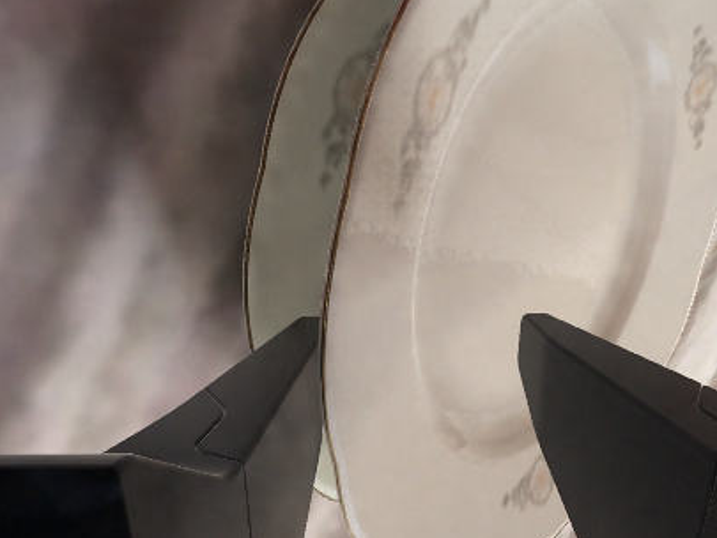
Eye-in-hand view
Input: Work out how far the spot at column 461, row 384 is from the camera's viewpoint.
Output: Roughly 6.0 in.
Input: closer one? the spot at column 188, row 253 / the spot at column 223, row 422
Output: The spot at column 223, row 422.
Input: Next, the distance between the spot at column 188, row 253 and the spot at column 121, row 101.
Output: Roughly 1.4 in.
